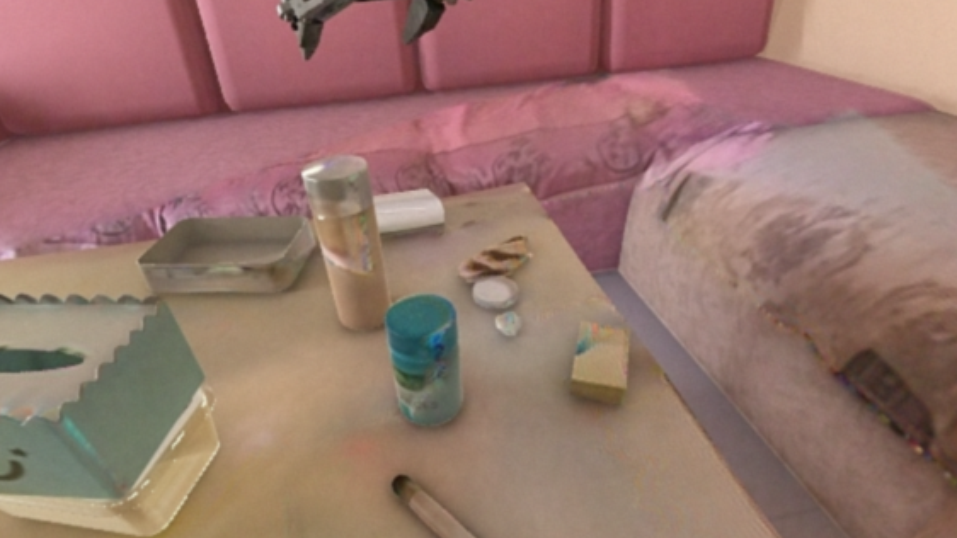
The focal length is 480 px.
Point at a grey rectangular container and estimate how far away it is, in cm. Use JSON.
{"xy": [174, 261], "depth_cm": 72.8}
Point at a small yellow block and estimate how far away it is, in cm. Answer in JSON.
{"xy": [598, 368], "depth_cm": 47.2}
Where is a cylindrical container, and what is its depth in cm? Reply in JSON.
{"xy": [363, 280], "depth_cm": 53.6}
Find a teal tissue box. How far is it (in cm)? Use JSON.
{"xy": [65, 453], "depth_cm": 30.3}
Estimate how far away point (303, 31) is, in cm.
33.1
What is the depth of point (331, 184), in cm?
46.3
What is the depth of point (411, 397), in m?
0.438
